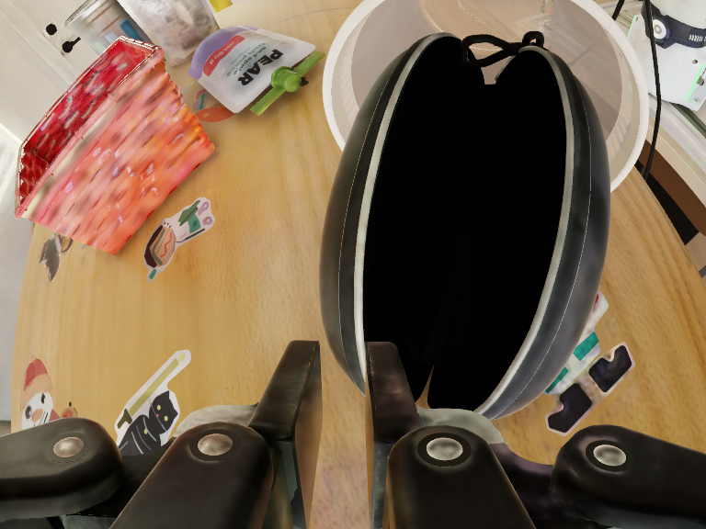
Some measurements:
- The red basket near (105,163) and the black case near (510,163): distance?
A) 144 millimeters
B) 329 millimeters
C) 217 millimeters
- C)
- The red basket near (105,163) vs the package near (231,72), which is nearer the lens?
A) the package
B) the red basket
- B)
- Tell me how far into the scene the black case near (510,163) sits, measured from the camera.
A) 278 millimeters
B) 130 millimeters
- B)
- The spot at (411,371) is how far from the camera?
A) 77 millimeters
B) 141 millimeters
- B)
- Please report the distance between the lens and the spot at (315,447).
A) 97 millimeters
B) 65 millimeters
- B)
